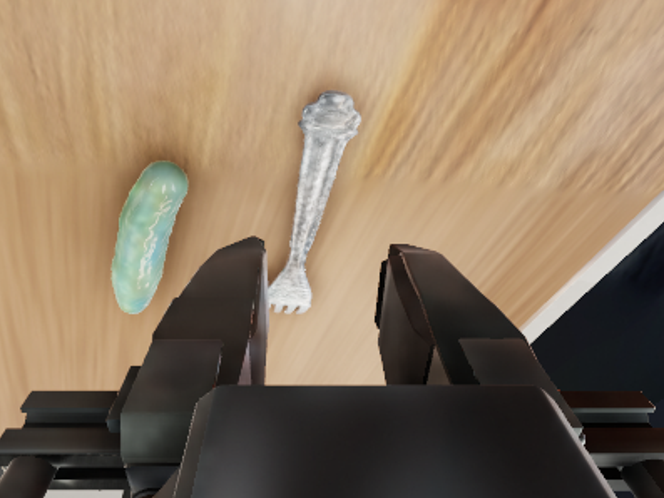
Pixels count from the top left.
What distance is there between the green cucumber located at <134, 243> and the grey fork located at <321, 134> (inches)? 3.0in.
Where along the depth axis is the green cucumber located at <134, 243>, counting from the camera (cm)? 14.5cm.
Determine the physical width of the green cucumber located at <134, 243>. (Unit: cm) 1.8cm.
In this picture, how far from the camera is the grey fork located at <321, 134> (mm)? 138mm.
